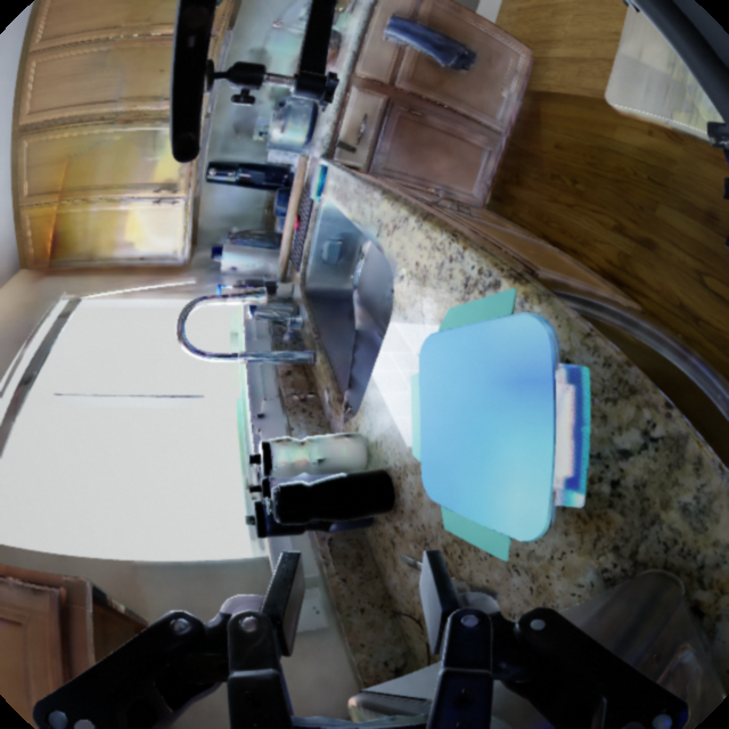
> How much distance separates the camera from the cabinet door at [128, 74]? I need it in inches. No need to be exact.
about 31 in
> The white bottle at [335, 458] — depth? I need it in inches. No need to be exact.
about 25 in
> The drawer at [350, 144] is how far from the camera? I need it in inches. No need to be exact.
about 43 in
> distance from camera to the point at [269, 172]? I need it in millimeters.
about 1342 mm
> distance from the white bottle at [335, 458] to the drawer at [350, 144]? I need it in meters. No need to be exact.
about 1.12 m
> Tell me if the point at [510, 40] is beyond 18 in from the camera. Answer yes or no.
yes
